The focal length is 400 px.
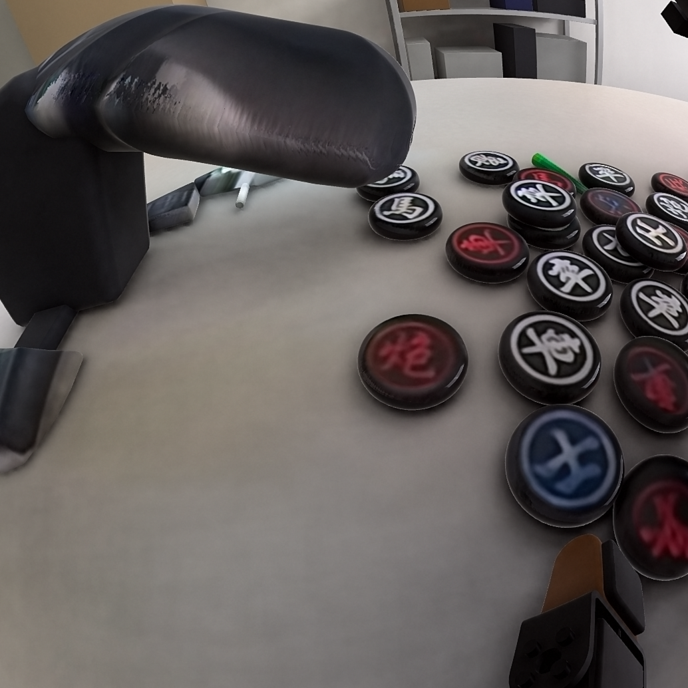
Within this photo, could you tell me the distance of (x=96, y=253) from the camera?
8.00 inches

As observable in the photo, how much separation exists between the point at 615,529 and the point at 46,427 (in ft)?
0.88

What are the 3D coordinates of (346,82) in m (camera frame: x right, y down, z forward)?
(0.003, -0.118, 0.152)

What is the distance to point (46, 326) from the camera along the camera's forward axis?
222mm

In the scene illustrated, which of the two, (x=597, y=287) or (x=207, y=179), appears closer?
(x=597, y=287)

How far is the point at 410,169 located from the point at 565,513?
0.779ft

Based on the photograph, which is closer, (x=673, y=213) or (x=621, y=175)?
(x=673, y=213)

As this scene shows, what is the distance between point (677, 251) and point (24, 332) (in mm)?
418

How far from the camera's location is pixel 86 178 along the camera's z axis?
6.53 inches

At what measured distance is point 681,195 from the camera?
0.672 feet

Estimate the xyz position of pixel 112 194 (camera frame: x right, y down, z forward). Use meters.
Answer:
(-0.133, -0.090, 0.194)

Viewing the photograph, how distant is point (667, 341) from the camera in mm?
134

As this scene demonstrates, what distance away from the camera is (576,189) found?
9.17 inches

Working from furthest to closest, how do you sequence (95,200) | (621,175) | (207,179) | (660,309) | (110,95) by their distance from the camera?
1. (207,179)
2. (621,175)
3. (95,200)
4. (660,309)
5. (110,95)

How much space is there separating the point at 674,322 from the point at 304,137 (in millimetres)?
188

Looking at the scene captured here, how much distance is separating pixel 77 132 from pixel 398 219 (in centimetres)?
17.9

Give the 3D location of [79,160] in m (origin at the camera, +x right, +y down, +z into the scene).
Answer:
(-0.132, -0.097, 0.156)

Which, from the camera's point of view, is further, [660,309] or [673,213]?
[673,213]

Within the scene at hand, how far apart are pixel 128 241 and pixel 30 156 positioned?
0.310 feet

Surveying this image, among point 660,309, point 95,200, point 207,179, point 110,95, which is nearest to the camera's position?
point 110,95

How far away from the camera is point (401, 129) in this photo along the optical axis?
0.17m

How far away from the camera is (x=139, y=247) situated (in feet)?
0.84

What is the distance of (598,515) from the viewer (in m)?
0.10
